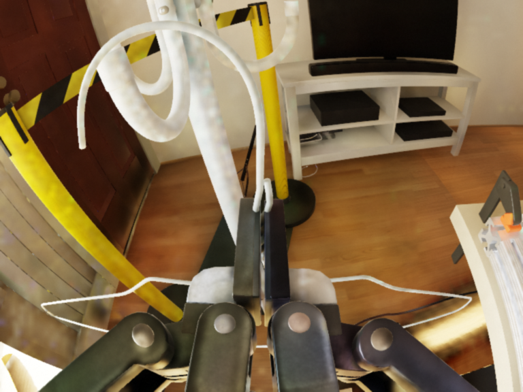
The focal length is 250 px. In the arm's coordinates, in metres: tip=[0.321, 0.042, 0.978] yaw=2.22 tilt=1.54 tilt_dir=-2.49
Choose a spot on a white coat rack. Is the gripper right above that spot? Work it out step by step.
White coat rack: at (212, 135)
Spot straight below the gripper: (300, 381)
Offset right in the image ≈ -0.069 m
Offset up in the image ≈ 0.198 m
Image right, in the arm's axes = (cos(yaw), sin(yaw)) = (cos(2.22), sin(2.22)) = (-0.605, 0.797)
Image up, in the arm's axes = (-sin(yaw), cos(yaw)) = (-0.797, -0.605)
Move = offset right × image right + offset up × image up = -0.069 × (-0.605, 0.797) + 0.198 × (-0.797, -0.605) = (-0.116, -0.175) m
Goal = tip + move = (0.321, 0.042) + (-0.116, -0.175) = (0.205, -0.133) m
Length of the move = √((-0.116)² + (-0.175)²) = 0.210 m
Lined up (within 0.02 m)? 0.210 ≥ 0.02, so no
